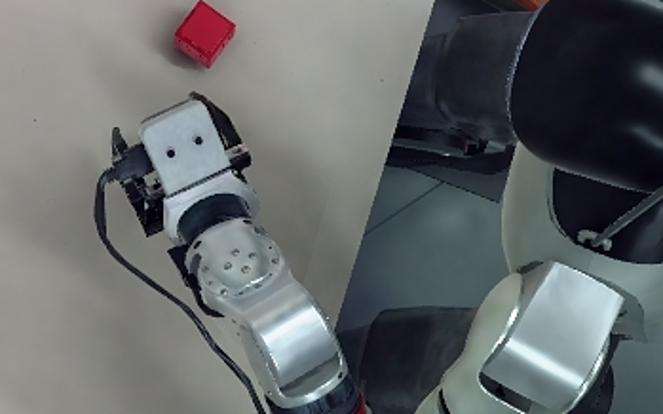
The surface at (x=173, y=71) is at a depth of 2.66 m.
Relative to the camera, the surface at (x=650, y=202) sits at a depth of 2.19 m.
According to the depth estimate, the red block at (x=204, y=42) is 2.62 m from the camera.
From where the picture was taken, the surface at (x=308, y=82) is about 2.66 m away.
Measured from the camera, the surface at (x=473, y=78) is 2.87 m away.
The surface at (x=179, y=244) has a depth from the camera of 2.53 m.
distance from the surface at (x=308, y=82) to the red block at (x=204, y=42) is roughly 0.09 m
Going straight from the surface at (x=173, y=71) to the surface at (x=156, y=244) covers 0.13 m.
